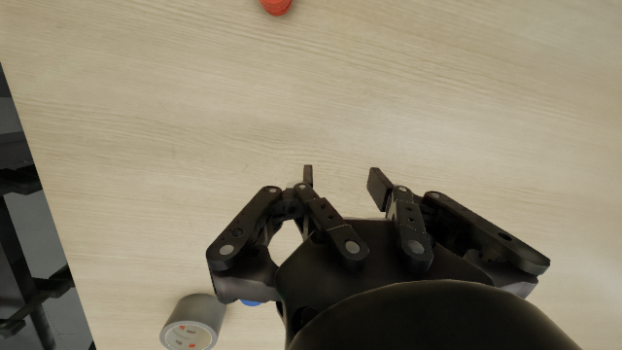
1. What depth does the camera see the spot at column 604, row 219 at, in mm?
367
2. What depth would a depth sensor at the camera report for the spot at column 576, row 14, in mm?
231
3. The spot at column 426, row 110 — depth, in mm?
260
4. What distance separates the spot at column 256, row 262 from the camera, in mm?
78
